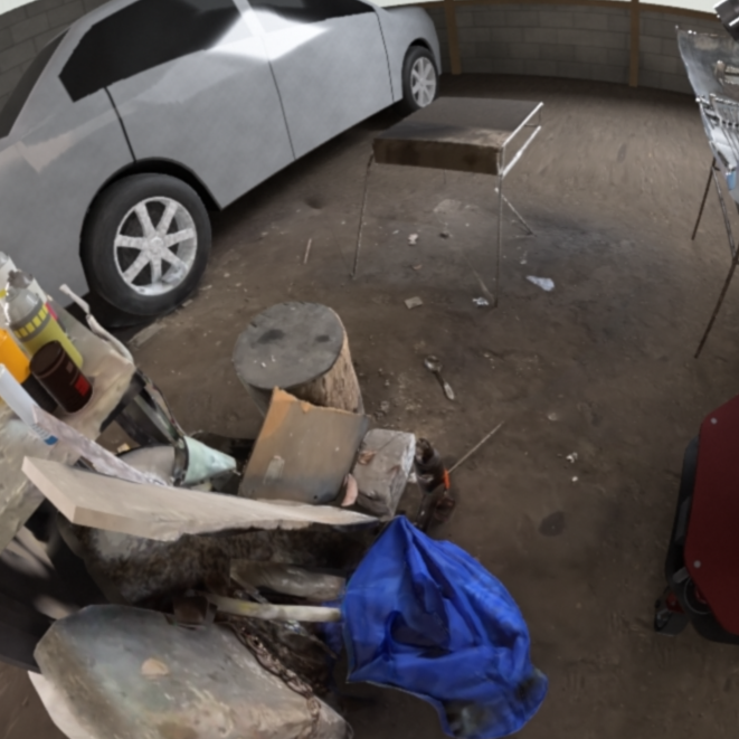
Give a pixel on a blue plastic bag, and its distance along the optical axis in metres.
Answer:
[479, 673], 0.680 metres

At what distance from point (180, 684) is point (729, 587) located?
0.861 m

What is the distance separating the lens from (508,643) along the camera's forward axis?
72.3cm

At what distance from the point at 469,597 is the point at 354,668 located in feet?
0.884

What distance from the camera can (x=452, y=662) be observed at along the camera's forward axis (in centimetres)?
70.1

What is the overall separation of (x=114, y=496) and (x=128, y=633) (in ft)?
1.248

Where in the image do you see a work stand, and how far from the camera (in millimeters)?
[475, 148], 1237 millimeters

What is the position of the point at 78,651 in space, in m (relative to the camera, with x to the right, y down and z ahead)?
(-0.460, 0.461, 0.487)

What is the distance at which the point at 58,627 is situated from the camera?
50.6cm

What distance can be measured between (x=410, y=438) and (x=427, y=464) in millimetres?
197

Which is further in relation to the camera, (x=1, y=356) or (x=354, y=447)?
(x=354, y=447)

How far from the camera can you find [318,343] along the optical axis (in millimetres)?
1049

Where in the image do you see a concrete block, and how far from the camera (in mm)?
(381,475), 1044 mm

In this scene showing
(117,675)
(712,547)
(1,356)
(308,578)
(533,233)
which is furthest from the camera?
(533,233)

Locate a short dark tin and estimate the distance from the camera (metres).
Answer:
(64, 368), 0.478 metres

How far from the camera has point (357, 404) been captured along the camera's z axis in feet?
3.964

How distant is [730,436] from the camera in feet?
2.143

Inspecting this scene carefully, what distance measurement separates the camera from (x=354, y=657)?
2.418 ft

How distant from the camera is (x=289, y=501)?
86.2 cm

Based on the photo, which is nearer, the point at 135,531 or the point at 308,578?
the point at 135,531

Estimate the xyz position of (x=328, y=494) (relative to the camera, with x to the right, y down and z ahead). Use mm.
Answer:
(-101, 298, 1007)
